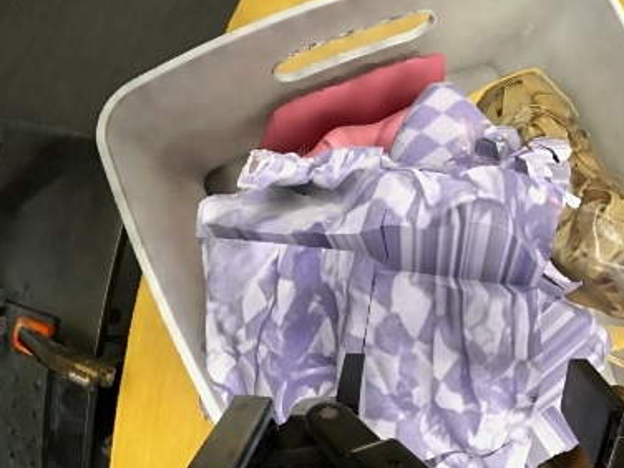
The range offset of the spot at pixel <263, 48> beyond the spot at pixel <495, 399> is 7.8cm.
The straight-line distance between the spot at pixel <263, 48> and the spot at pixel <53, 100> is 120.3cm.
Looking through the camera, the spot at pixel <322, 286> is about 19.3cm away.
The distance between the camera and the spot at pixel <150, 410> comes out to 37.0cm.
The image puts the spot at pixel <123, 55> at a depth of 117.4cm.
As for the spot at pixel <359, 35> and the spot at pixel <53, 100>, the farther away is the spot at pixel <53, 100>.
As the crow flies, the spot at pixel <123, 55> to the spot at pixel <495, 399> is 129.5cm.
